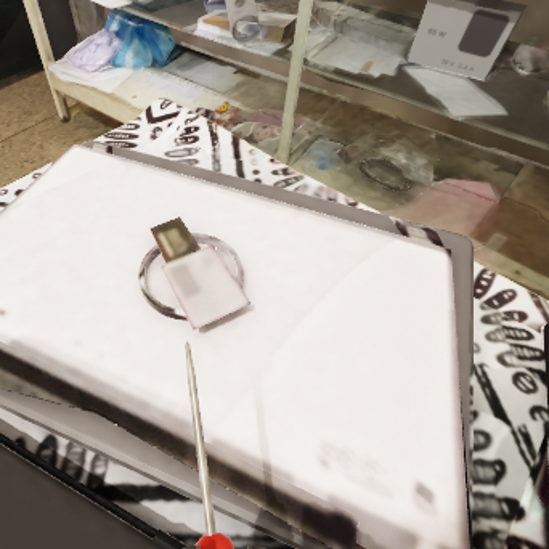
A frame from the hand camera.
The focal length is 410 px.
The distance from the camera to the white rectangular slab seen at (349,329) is 24.5 centimeters.
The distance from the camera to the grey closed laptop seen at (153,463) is 19.0 centimeters.
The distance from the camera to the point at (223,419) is 20.3 centimeters.
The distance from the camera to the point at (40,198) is 28.2 centimeters.
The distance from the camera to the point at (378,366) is 23.3 centimeters.
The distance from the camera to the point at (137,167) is 31.5 centimeters.
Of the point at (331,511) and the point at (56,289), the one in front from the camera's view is the point at (331,511).
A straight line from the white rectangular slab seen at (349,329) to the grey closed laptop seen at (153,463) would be 12.6 centimeters long.
